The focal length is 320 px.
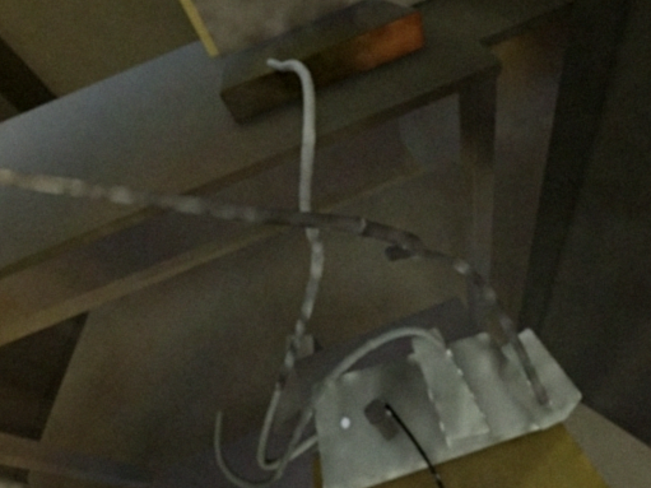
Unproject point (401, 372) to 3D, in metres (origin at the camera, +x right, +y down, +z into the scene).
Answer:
(0.076, 0.125, 0.327)

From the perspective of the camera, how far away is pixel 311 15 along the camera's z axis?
424 millimetres

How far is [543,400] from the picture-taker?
0.604 ft

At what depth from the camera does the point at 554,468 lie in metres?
0.269

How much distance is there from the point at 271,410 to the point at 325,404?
0.052 m

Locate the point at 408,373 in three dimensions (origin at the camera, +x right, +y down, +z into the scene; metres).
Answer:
(0.082, 0.125, 0.324)

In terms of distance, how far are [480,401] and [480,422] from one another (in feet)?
0.161

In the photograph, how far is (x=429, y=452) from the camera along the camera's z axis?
282mm

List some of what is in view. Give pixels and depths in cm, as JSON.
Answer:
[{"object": "dark case", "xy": [367, 23], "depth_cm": 32.2}]

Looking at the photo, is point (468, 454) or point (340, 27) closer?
point (468, 454)

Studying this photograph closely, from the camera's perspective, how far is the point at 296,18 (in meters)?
0.423

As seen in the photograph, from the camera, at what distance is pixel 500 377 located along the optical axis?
0.957ft

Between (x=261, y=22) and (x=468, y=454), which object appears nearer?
(x=468, y=454)

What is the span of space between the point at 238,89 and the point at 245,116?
0.094 ft

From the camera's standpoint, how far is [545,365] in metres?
0.240

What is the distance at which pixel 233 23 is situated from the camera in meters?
0.414

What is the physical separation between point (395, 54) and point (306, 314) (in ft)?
0.924

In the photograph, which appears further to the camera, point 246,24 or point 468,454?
point 246,24
